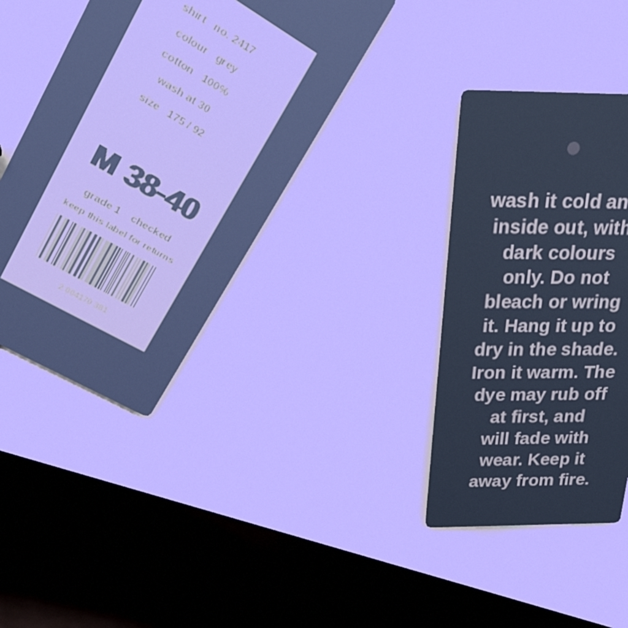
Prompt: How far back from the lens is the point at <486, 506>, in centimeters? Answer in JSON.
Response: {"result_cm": 20.8}

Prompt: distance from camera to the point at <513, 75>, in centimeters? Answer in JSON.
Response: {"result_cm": 17.5}

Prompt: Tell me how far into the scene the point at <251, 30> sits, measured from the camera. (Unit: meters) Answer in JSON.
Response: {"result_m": 0.164}

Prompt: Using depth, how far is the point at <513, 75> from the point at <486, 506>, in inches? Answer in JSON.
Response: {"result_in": 4.6}

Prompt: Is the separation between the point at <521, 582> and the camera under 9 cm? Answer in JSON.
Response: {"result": false}

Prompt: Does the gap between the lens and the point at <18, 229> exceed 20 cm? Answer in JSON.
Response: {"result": false}

